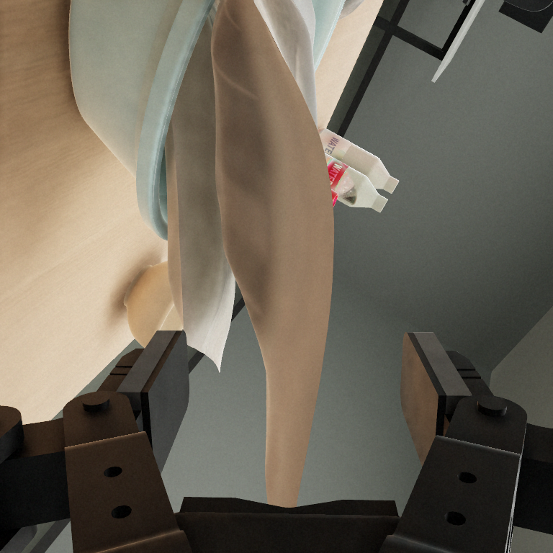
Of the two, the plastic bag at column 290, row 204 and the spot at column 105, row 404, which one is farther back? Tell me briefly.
the plastic bag at column 290, row 204
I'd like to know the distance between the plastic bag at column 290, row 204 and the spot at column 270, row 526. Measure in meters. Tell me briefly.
approx 0.135 metres
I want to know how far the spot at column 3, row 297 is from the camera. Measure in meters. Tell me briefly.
Somewhere near 0.366 metres.
